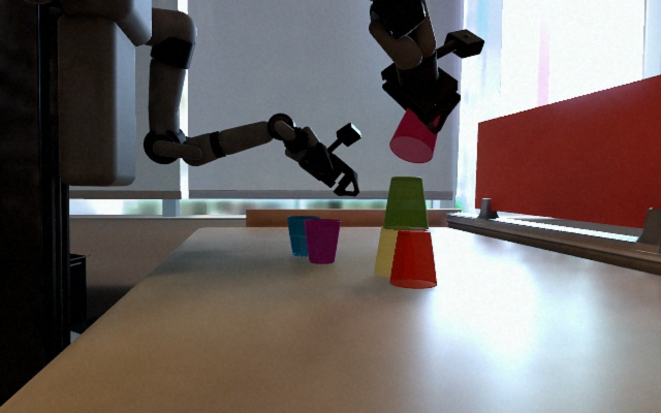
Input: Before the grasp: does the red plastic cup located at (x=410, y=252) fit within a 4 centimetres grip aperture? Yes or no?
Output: no
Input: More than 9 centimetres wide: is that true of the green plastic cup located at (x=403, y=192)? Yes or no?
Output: no
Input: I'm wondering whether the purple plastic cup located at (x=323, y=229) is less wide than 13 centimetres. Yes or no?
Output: yes
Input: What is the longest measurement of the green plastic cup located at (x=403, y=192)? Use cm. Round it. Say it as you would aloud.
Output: nine centimetres
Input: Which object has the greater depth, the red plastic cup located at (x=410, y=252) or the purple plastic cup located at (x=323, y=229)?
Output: the purple plastic cup
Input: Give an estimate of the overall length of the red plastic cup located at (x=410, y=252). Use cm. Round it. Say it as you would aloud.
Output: nine centimetres
